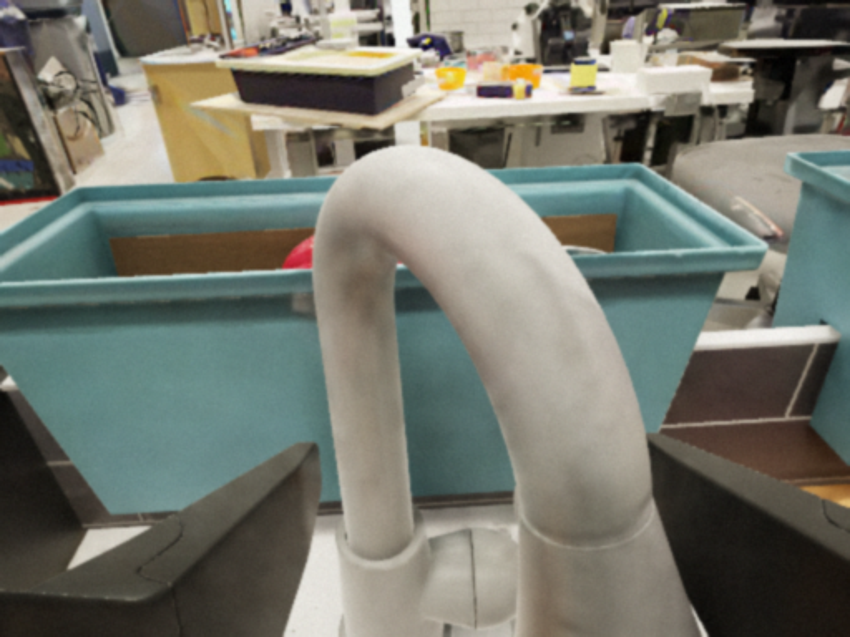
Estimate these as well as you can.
Is the separation between pixel (x=752, y=259) and the tool tip below 5cm? (Y/N)
=> N
Please report the distance between the fingertips and pixel (x=435, y=398). (Unit: cm)
=> 9cm
Give me the in-plane correction for aiming the gripper at pixel (x=118, y=501). (Unit: cm)
=> Left: 14cm, then down: 8cm
Forward distance along the approach axis, fingertips to pixel (x=118, y=501) (cm)?
=> 10cm
